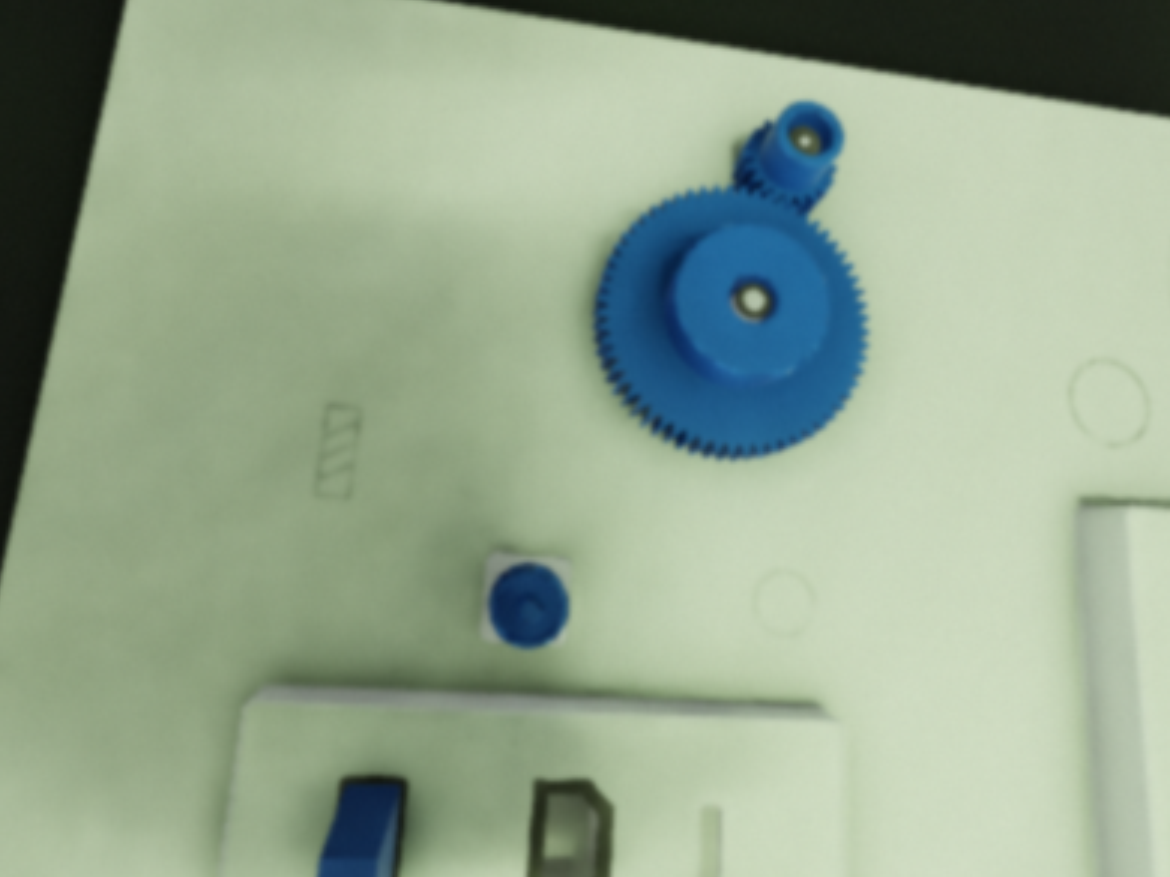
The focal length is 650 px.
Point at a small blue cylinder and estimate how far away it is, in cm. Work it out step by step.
Location: (528, 606)
Edges: (499, 577), (556, 634)
Size in the image = √((556 − 499)² + (634 − 577)²) = 81 px
Actual size ≈ 1.4 cm
Distance from the camera = focal length × actual size / size in the image = 650 × 1.4 / 81 = 11.2 cm
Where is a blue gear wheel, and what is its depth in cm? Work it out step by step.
Location: (791, 360)
Edges: (607, 261), (855, 386)
Size in the image = √((855 − 607)² + (386 − 261)²) = 278 px
Actual size ≈ 6.1 cm
Distance from the camera = focal length × actual size / size in the image = 650 × 6.1 / 278 = 14.3 cm
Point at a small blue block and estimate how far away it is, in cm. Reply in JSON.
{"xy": [369, 842], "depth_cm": 10.6}
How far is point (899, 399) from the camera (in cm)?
15.7
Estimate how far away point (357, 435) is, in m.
0.139
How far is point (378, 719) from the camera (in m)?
0.122
